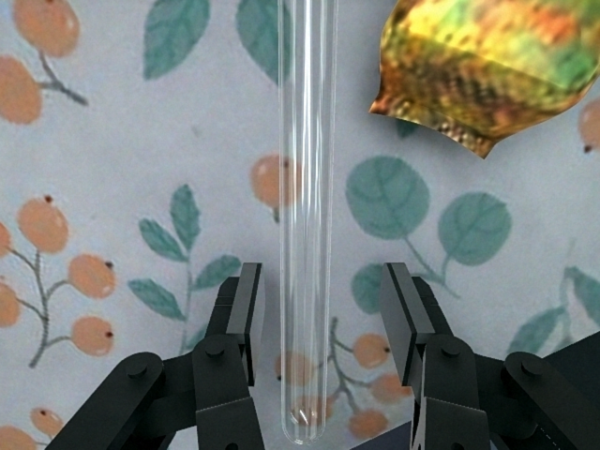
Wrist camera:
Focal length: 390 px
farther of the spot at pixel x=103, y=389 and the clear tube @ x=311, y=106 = clear tube @ x=311, y=106
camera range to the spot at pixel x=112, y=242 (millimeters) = 163
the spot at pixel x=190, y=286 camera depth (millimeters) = 170
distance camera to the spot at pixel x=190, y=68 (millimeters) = 145
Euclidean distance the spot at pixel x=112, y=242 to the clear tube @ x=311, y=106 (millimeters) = 100
